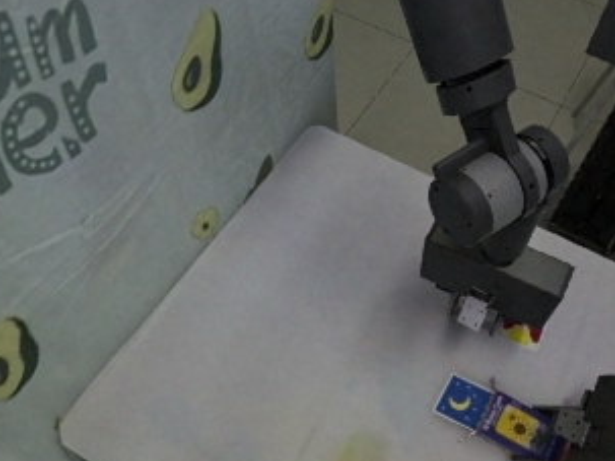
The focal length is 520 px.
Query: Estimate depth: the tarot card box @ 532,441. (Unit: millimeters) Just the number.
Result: 564
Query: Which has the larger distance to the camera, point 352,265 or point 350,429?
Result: point 352,265
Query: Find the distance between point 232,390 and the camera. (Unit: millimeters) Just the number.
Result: 671
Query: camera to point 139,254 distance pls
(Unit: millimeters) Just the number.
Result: 664
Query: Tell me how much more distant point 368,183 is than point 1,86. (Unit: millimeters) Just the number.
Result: 384
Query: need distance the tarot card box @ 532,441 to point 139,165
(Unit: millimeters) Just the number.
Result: 542
